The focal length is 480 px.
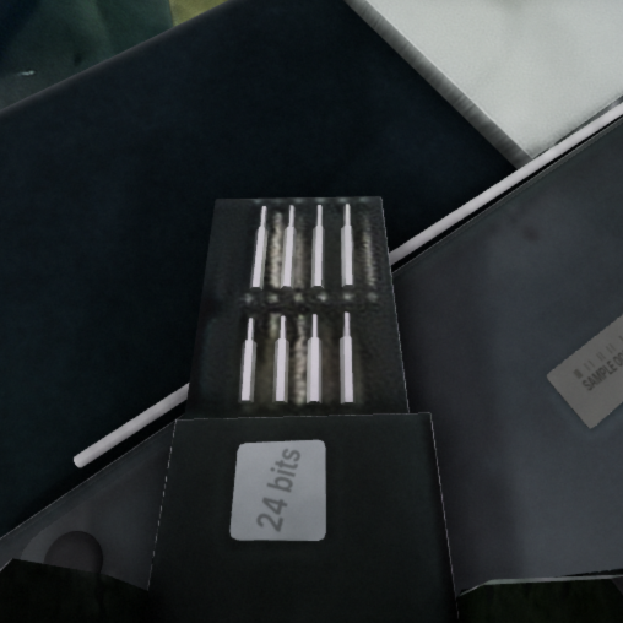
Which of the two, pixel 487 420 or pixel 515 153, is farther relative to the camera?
pixel 515 153

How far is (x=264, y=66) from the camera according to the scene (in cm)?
20.0

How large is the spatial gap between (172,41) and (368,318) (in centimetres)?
16.0

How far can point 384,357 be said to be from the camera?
116 millimetres

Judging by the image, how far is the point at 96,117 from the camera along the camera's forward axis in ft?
0.624

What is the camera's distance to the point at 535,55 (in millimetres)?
192

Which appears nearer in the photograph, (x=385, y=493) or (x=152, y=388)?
(x=385, y=493)

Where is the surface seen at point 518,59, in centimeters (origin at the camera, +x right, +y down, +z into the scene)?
(8.2, -10.0, 19.2)

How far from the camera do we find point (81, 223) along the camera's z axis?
6.86 inches

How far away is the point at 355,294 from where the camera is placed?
0.125m

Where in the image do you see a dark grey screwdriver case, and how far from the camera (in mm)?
[304,329], 120 mm

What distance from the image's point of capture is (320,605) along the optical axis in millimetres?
85

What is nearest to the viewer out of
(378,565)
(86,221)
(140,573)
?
(378,565)

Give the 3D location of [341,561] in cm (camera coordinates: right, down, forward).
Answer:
(0.6, 4.6, 8.9)

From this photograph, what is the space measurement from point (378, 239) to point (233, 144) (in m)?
0.084

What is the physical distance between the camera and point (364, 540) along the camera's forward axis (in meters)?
0.090

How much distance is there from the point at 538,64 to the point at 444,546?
7.30 inches

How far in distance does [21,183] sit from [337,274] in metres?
0.131
